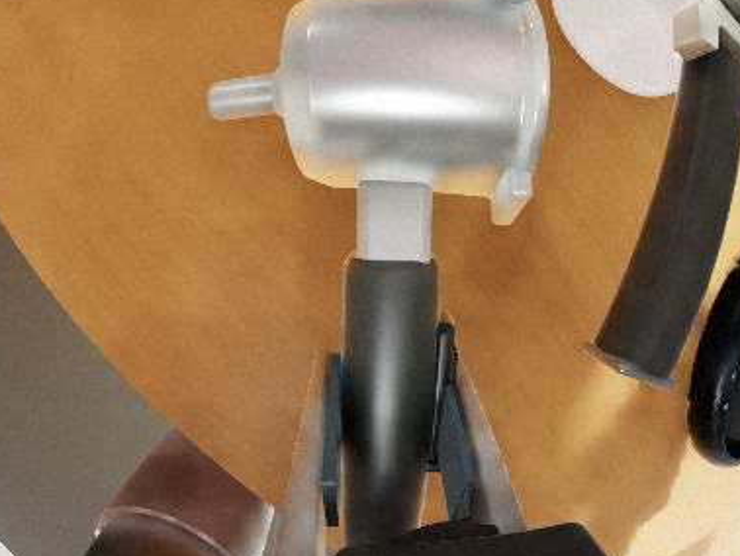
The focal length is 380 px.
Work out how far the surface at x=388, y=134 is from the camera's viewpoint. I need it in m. ~0.070 meters
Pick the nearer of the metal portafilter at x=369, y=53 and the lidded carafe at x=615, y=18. the metal portafilter
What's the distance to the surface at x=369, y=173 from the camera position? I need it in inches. ~3.2 inches
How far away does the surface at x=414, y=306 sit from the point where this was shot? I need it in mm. ~86 millimeters
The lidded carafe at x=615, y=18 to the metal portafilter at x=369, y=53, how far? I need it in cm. ~11.5 centimeters
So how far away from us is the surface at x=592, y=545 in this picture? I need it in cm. ~2.2 centimeters
